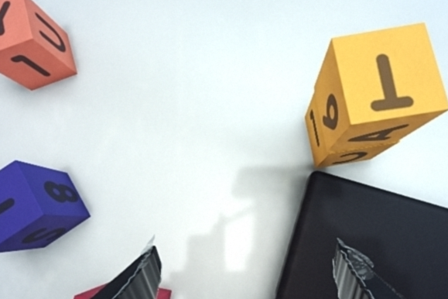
The horizontal and vertical correction to target the orange letter block at (7, 32) is 7.8 inches to the left and 3.2 inches up.
The axial distance from the jaws to the yellow letter block at (402, 86) is 2.3 inches.
The yellow letter block at (402, 86) is positioned to the gripper's right.
The separation between the fingertips and the surface at (261, 279) measures 4.5 inches.
Measured against the surface at (350, 198) and the surface at (426, 12), the gripper tips sit closer to the surface at (350, 198).
Along where the gripper points, the separation between its tips and the orange letter block at (7, 32) is 6.3 inches.
